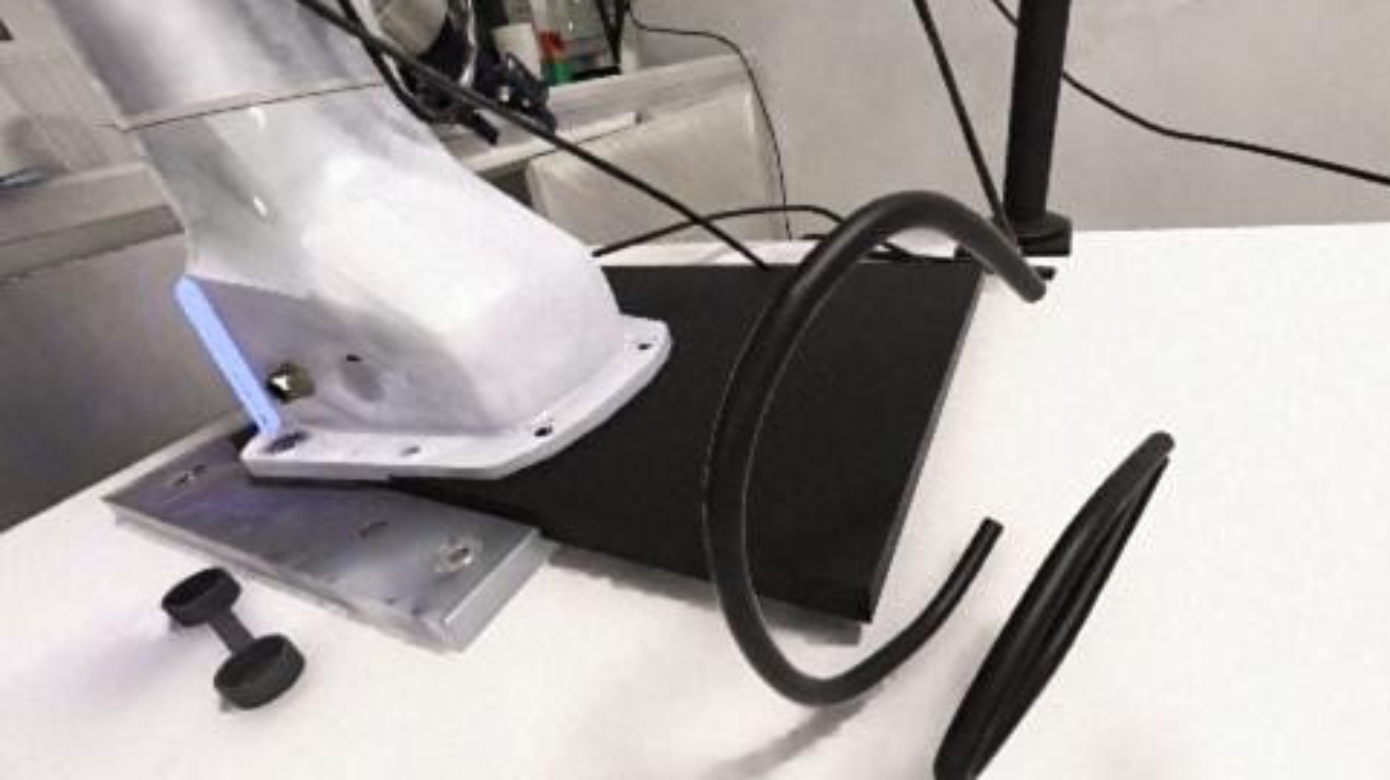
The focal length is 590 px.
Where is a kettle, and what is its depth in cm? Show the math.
Location: (582, 15)
Opposite edges: (546, 20), (623, 12)
Size in pixels = sqrt((623 - 546)^2 + (20 - 12)^2) = 77 px
Physical size: about 19.0 cm
Distance from the camera = focal length * physical size / size in pixels = 590 * 19.0 / 77 = 145.6 cm
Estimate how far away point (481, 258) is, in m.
0.245
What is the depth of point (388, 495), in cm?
25.4
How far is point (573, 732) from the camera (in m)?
0.165
